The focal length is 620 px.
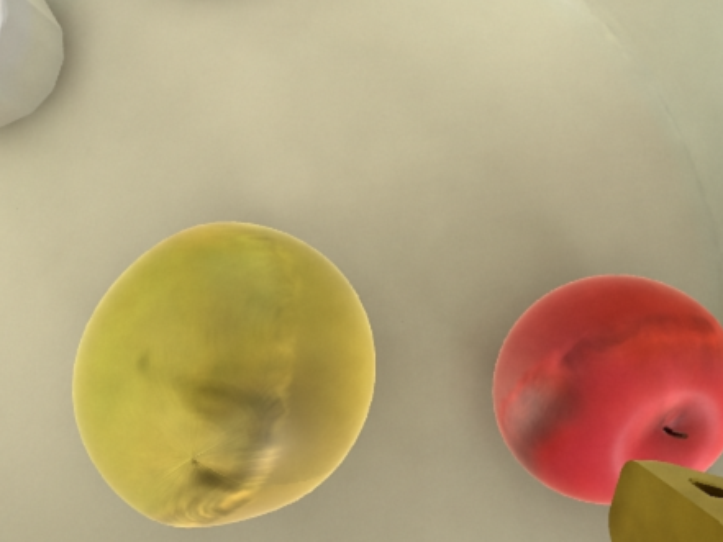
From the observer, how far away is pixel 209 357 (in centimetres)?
14.2

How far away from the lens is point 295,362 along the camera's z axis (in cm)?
14.9

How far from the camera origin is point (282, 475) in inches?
6.06

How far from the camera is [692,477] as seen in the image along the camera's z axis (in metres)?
0.086

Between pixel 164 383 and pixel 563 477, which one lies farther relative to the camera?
pixel 563 477

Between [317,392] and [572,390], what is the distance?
75mm

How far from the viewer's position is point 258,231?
0.176m

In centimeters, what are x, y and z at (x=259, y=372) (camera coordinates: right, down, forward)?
(-2.4, 2.4, 14.4)

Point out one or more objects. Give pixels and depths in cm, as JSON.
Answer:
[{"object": "red apple", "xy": [617, 365], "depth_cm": 17.6}, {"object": "yellow mango", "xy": [213, 367], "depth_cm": 14.2}]

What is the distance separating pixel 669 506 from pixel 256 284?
0.101 meters

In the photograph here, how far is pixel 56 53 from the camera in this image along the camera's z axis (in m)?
0.236

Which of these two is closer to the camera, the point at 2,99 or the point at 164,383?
the point at 164,383

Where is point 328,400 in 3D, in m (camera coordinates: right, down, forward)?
(-0.009, 0.033, 0.157)

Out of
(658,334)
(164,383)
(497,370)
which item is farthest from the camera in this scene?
(497,370)

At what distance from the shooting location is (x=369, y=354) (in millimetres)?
177

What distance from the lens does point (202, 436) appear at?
143 mm

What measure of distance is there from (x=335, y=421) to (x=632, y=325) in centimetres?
8.8
